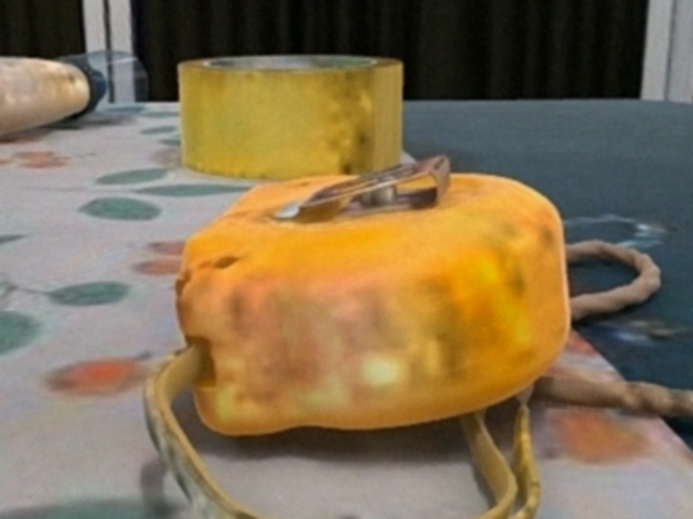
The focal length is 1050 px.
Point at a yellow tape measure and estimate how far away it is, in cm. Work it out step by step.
Position in the image: (417, 282)
Endpoints: (181, 329), (566, 267)
Size in pixels = sqrt((566 - 181)^2 + (329 - 267)^2) = 390 px
True size ≈ 6.5 cm
Depth = focal length * true size / size in pixels = 1050 * 6.5 / 390 = 17.5 cm
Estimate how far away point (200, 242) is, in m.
0.184
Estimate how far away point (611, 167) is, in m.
0.470
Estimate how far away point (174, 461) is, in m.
0.150
